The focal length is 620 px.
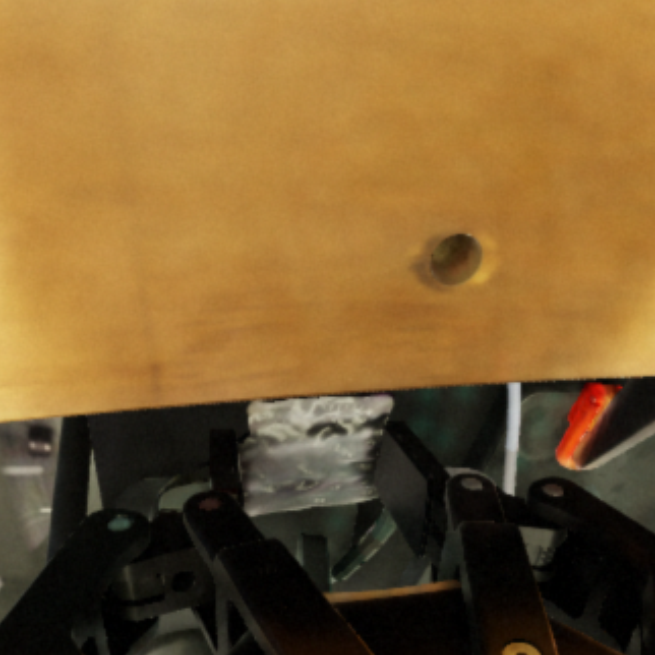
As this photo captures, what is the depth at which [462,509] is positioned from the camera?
0.12 meters

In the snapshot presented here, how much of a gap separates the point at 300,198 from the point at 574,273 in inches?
1.67

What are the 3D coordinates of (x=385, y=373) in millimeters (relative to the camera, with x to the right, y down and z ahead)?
(9, 7, 91)

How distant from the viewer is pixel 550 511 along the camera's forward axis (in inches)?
4.85

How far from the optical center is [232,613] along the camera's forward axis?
9.4cm

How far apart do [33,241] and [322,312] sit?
1.48 inches

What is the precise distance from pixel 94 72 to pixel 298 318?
1.59 inches

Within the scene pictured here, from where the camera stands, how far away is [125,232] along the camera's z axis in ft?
0.22

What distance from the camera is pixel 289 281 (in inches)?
3.06

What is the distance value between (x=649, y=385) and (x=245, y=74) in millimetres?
186

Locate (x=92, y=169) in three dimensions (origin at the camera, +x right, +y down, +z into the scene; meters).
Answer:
(-0.025, -0.018, 0.063)

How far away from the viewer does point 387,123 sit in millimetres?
67

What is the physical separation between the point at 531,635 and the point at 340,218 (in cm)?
6.2

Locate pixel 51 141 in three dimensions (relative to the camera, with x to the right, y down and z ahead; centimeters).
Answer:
(-2.8, -2.1, 5.9)

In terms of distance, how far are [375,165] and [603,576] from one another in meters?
0.09

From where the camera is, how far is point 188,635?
0.31 metres

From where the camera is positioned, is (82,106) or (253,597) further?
(253,597)

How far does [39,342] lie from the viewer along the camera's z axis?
0.245 feet

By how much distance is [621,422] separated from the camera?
0.21m

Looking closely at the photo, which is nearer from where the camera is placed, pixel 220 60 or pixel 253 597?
pixel 220 60
